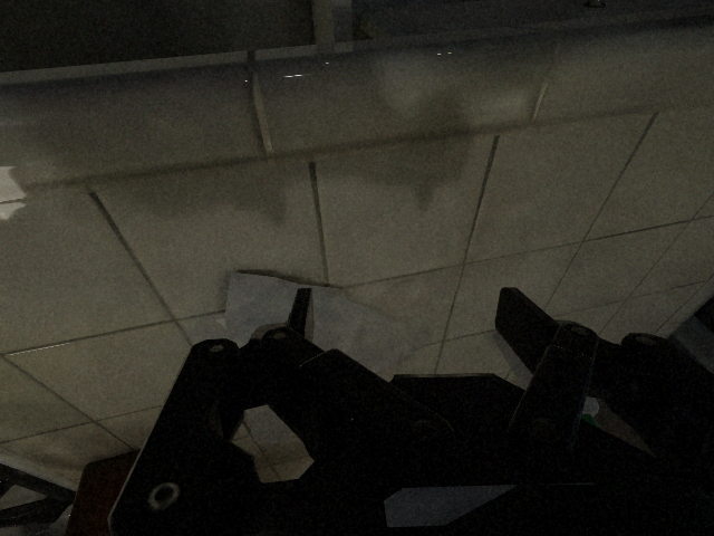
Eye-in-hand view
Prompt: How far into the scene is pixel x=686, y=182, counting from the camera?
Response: 276 millimeters.

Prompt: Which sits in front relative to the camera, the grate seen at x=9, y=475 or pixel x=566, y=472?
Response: Pixel x=566, y=472.

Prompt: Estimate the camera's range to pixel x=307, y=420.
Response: 99 millimeters.

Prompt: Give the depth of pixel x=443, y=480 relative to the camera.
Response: 66 millimeters.

